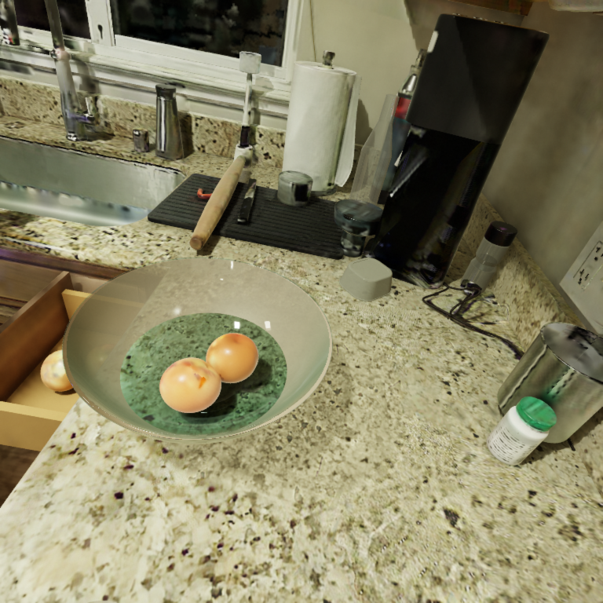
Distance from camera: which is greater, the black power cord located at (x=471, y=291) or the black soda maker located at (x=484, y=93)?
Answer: The black power cord is the farther one.
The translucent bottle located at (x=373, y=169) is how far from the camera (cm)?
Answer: I'd say 92.9 cm.
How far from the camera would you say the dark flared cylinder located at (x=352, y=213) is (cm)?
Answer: About 74.9 cm.
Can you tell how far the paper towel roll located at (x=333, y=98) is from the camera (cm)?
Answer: Depth: 90.2 cm.
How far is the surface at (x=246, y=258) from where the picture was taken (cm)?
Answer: About 74.0 cm from the camera.
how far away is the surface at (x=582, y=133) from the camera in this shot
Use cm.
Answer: 63.2 cm or so.
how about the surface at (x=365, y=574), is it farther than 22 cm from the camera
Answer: yep
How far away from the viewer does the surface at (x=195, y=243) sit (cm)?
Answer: Roughly 69.7 cm.
